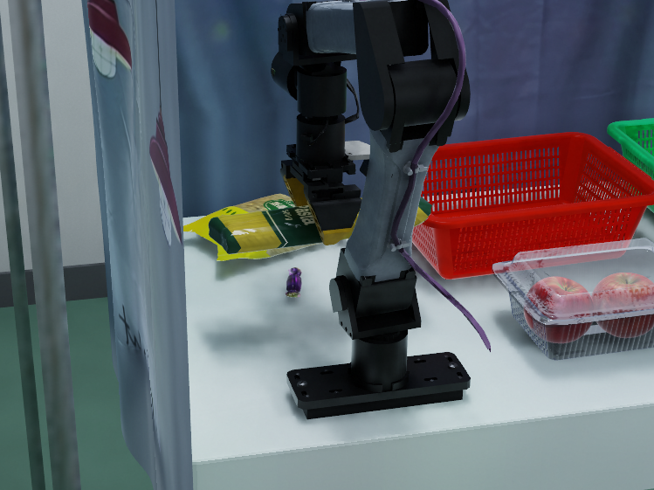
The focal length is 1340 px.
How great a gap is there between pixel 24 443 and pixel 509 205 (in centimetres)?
125.3

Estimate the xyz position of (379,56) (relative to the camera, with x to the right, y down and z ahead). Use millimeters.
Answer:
(49, -178, 1262)

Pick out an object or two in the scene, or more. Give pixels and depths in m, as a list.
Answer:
- red plastic basket (461,256): 1.835 m
- yellow spaghetti package (221,228): 1.562 m
- purple wrapped candy (292,284): 1.724 m

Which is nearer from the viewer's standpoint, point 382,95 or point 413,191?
point 382,95

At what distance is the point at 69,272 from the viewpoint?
326.2 cm

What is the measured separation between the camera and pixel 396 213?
1.353m

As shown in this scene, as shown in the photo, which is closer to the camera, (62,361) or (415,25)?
(62,361)

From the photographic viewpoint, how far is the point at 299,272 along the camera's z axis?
1.774 metres

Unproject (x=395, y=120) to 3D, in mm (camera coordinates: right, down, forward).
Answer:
(66, -119, 1271)

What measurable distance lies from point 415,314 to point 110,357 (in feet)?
5.562

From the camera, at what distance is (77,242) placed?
324.7 cm

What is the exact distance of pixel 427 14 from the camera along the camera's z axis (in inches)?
50.79

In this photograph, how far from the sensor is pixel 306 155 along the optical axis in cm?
154.7

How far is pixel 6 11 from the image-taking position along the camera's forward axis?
2975 mm

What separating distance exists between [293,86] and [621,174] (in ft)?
1.804

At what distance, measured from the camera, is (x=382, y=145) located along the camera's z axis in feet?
4.292

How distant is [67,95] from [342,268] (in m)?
1.775

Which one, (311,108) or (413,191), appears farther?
(311,108)
